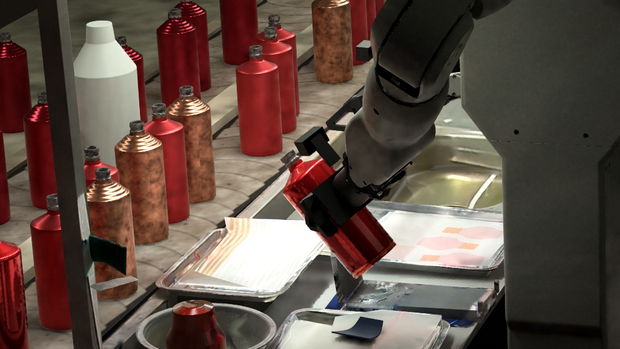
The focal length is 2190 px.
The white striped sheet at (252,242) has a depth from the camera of 3.58m.
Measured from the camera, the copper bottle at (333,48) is 4.50m away.
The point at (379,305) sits 3.43m from the camera.
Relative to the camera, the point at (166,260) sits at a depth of 3.58m.
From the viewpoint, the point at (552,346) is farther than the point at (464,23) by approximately 0.73m.
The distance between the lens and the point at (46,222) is 3.27m.
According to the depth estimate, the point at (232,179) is 3.96m from the camera.
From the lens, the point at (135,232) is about 3.65m away.
